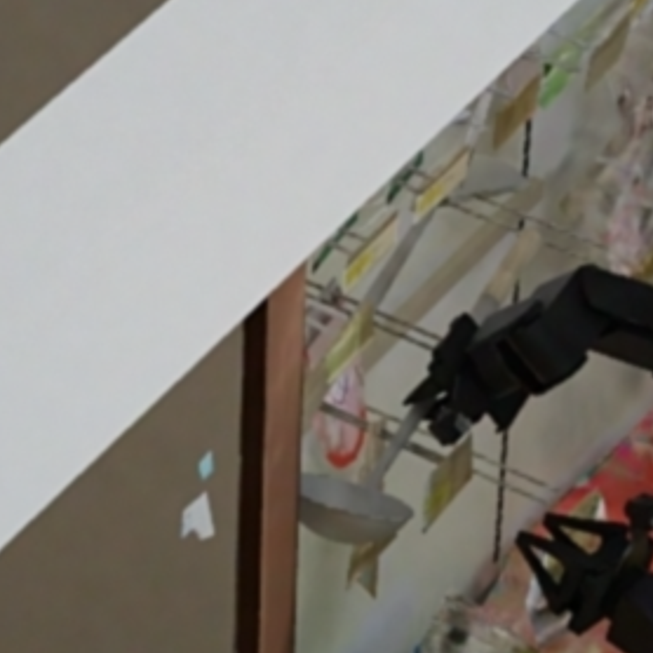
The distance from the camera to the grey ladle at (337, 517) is 4.1 meters.
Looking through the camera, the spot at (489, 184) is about 4.6 meters away.
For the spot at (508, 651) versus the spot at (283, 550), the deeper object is the spot at (508, 651).
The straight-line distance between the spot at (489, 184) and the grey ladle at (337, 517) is 0.6 meters.
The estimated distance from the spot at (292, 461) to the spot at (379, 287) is 0.5 meters.
